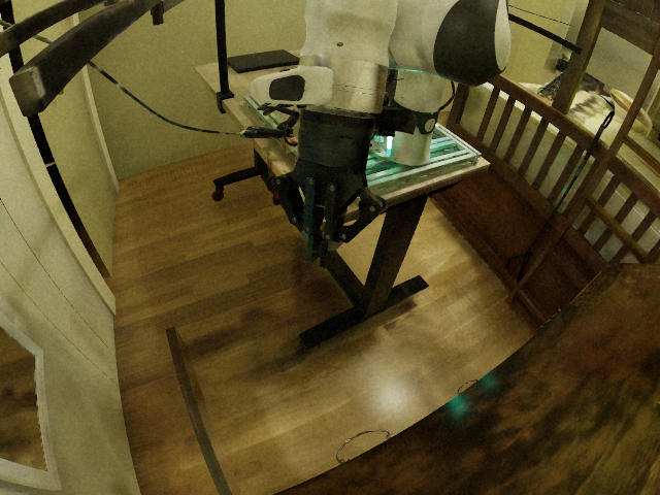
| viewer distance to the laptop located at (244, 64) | 4.3 feet |
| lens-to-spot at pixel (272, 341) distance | 4.4 feet |
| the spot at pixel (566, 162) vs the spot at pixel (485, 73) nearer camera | the spot at pixel (485, 73) |
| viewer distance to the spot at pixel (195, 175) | 6.7 feet |
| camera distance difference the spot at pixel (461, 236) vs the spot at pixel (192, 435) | 2.6 feet |
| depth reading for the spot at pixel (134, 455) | 3.1 feet |
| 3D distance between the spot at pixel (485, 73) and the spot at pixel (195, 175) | 6.8 feet |
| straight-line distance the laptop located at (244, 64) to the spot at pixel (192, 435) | 5.1 feet |
